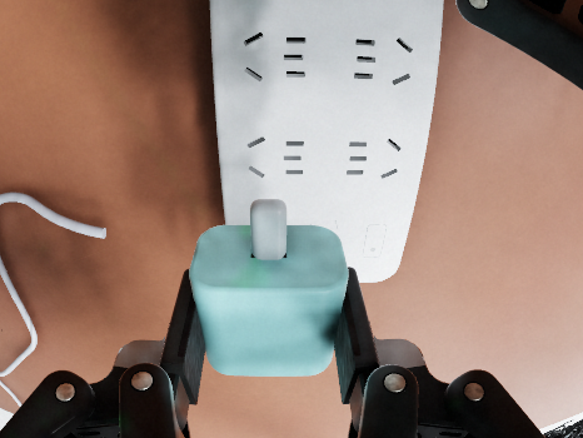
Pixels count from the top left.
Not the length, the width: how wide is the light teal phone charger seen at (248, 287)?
40 mm

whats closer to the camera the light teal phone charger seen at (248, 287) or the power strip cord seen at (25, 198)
The light teal phone charger

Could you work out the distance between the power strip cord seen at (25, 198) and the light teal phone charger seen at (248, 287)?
178 mm

